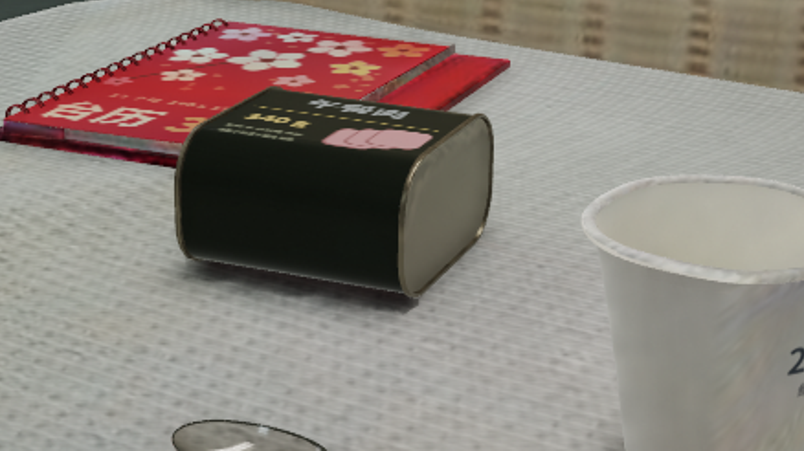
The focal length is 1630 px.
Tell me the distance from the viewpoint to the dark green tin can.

55.3 centimetres

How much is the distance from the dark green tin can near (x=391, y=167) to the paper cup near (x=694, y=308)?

17.6 centimetres

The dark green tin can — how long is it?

12.1 centimetres

